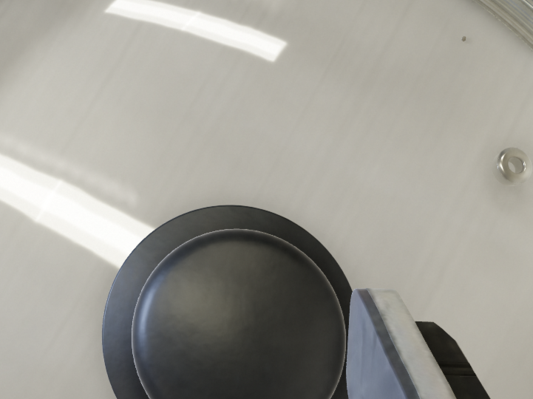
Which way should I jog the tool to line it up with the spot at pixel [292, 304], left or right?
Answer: From what I can see, right.
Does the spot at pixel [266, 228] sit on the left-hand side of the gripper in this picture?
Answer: no
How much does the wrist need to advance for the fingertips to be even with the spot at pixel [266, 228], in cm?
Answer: About 5.0 cm.
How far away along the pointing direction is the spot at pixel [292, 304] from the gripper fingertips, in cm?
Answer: Something like 2.1 cm.
